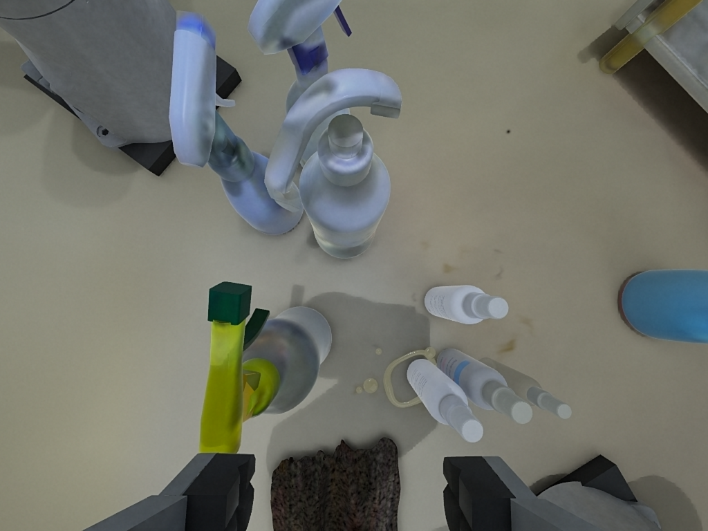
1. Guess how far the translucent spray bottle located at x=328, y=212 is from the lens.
About 18.7 cm from the camera.
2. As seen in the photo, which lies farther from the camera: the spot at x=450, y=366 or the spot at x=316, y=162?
Farther: the spot at x=450, y=366
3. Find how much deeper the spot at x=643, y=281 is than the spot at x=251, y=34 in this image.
Roughly 14.8 cm farther from the camera.
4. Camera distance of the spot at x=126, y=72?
Somewhere near 24.9 cm.
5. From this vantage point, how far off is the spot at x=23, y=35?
It's about 20.5 cm away.
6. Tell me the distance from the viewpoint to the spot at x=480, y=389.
It's roughly 23.0 cm from the lens.
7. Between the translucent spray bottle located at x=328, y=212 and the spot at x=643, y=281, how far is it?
That's roughly 39.5 cm.
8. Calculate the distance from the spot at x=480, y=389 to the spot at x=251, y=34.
My estimate is 31.9 cm.
